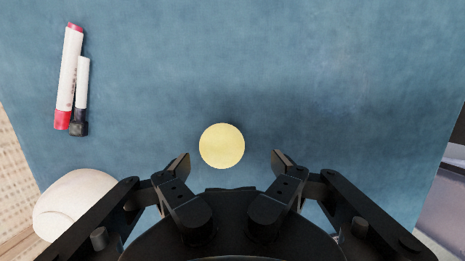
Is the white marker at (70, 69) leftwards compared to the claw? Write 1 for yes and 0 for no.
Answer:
1
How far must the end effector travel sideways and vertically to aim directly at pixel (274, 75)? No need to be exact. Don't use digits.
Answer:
Six centimetres right, ten centimetres up.
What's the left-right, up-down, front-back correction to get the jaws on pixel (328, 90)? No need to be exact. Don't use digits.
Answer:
Fifteen centimetres right, seven centimetres up, eight centimetres forward.
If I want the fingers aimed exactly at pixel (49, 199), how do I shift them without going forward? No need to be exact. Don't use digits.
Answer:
Twenty-five centimetres left, seven centimetres down.
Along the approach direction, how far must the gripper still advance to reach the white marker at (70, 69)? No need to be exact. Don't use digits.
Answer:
Six centimetres.
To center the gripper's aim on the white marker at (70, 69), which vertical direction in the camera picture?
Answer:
Up.
